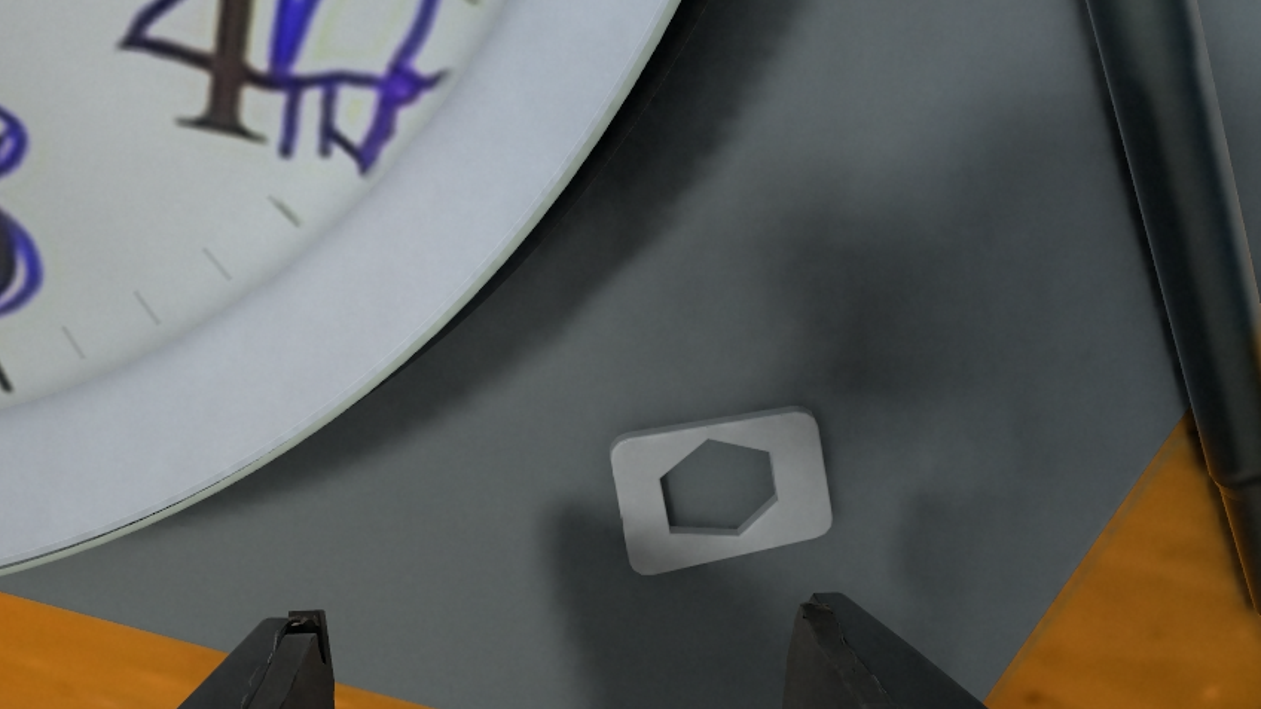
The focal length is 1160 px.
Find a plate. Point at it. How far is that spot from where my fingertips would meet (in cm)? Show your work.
Where the fingertips would meet: pixel (555, 662), depth ≈ 10.0 cm
Plate: pixel (799, 491), depth ≈ 16.8 cm
Forward = object depth − fingertip depth = 16.8 − 10.0 = 6.8 cm
Right of the fingertips ≈ 3.9 cm
Down from the fingertips ≈ -0.7 cm
Distance = √(forward² + right² + down²) = √(6.8² + 3.9² + (-0.7)²) = 7.9 cm
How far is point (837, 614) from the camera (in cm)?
9.2
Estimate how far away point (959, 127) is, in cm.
14.8
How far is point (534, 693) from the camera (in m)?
0.189
